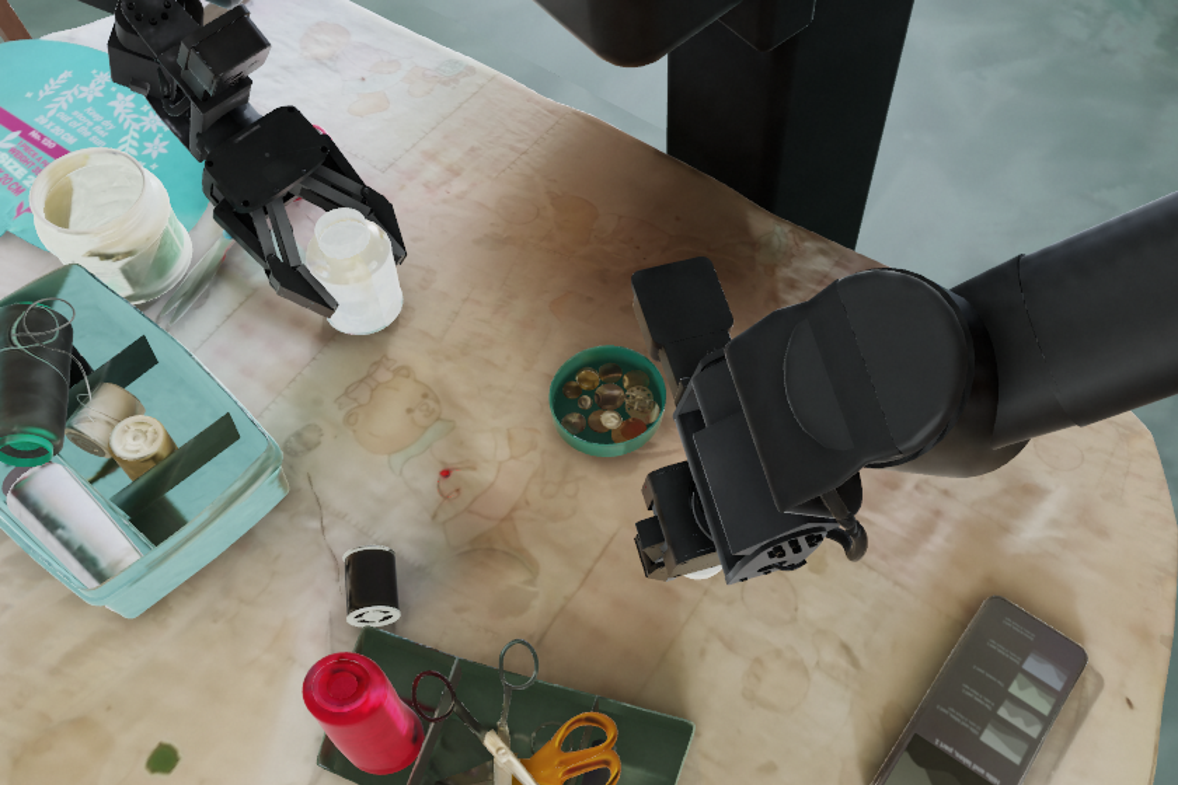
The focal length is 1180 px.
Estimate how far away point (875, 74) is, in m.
1.09
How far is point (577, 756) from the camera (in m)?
0.71
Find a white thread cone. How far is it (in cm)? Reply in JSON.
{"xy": [76, 540], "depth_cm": 75.3}
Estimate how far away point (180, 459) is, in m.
0.80
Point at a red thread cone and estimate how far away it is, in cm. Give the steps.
Position in the image: (372, 732)
Edges: (330, 738), (393, 689)
Apparent size = √((393 - 330)² + (738 - 689)²) = 80 px
Actual size ≈ 4.7 cm
Depth = focal length × actual size / apparent size = 1180 × 4.7 / 80 = 69.3 cm
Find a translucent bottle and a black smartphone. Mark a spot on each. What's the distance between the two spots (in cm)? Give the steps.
Translucent bottle: pixel (349, 246), depth ≈ 81.0 cm
Black smartphone: pixel (990, 749), depth ≈ 74.8 cm
Gap in the image plane ≈ 53.9 cm
Depth gap = 81.0 - 74.8 = 6.2 cm
Total distance = √(gap in the image plane² + depth gap²) = √(53.9² + 6.2²) = 54.3 cm
